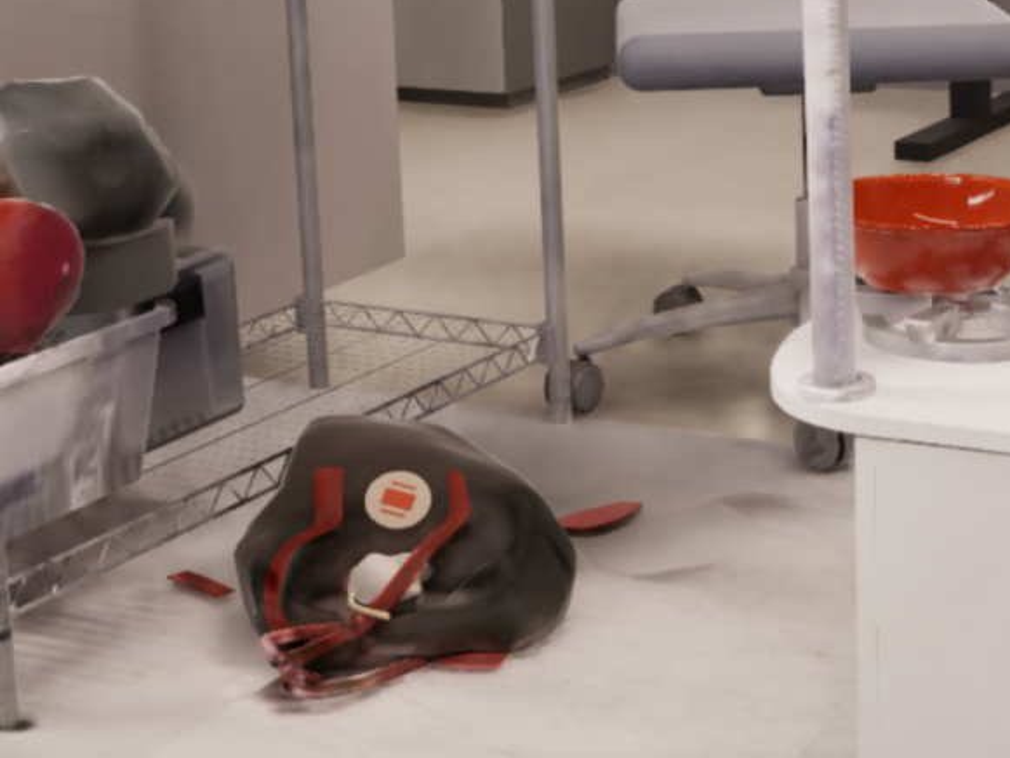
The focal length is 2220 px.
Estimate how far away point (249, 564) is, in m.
2.012
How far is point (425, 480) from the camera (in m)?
2.108
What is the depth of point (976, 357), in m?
1.308
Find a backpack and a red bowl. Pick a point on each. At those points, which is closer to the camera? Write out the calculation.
Backpack: pixel (447, 548), depth ~ 204.9 cm
Red bowl: pixel (932, 239), depth ~ 132.2 cm
Compare the depths: 132.2 < 204.9
Closer: red bowl
